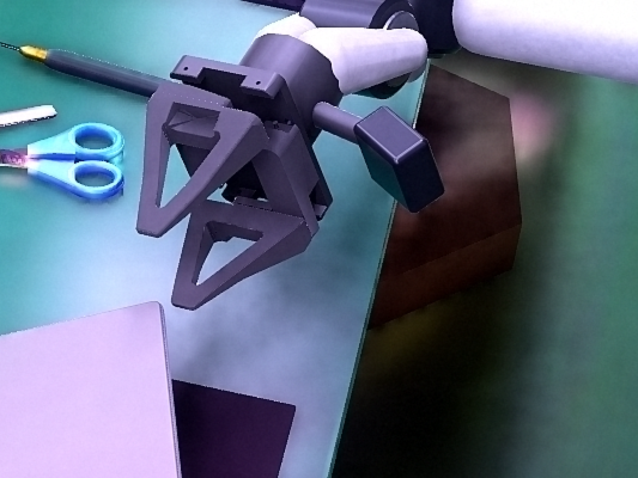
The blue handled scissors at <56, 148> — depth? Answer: The blue handled scissors at <56, 148> is at a depth of 5.8 ft.
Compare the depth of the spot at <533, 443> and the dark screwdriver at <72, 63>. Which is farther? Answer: Comparing the spot at <533, 443> with the dark screwdriver at <72, 63>, the object at greater depth is the spot at <533, 443>.
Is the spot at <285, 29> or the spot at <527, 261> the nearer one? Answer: Depth-wise, of the spot at <285, 29> and the spot at <527, 261>, the nearer is the spot at <285, 29>.
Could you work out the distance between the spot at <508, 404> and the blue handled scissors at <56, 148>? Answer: The real-world distance between the spot at <508, 404> and the blue handled scissors at <56, 148> is approximately 3.4 ft.
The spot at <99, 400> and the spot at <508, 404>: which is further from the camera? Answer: Of the two, the spot at <99, 400> and the spot at <508, 404>, the farther is the spot at <508, 404>.
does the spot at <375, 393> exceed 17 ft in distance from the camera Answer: nope
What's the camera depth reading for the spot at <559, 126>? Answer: Along the camera's viewing axis, the spot at <559, 126> is 9.9 ft out.
